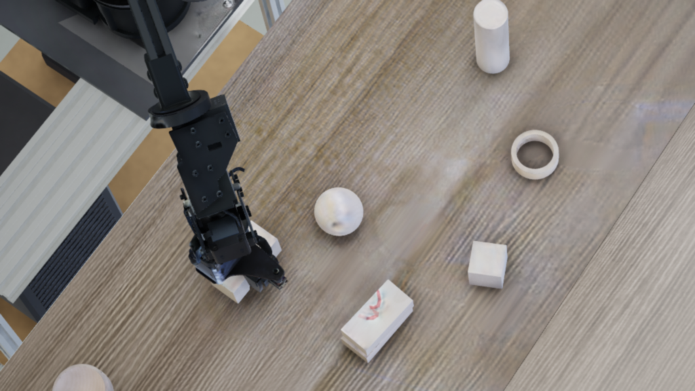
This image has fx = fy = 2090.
[request] Tell me the distance between the flat wooden block at (349,343) and the wooden cylinder at (490,52). Use m.
[reply] 0.28
[request] Tell me the distance between the cube at (494,256) and the point at (114,314). Use m.
[reply] 0.33
[request] Tell me the distance between the point at (263,349) and the wooden ball at (345,215). Use m.
[reply] 0.14
[request] Tell me the distance between the point at (355,343) and the ring at (550,141). Use m.
[reply] 0.25
[request] Tell me the distance between the point at (445,302) and the point at (240,316). Use m.
[reply] 0.18
[request] Tell me the distance between the point at (79,6) and the point at (231,163). Use m.
[reply] 0.20
[request] Looking at this photo, what's the depth of the ring at (550,141) in m?
[reply] 1.83
